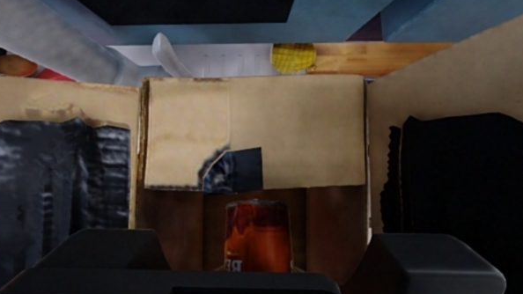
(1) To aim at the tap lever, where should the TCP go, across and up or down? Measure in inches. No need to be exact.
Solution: left 2 in; up 5 in
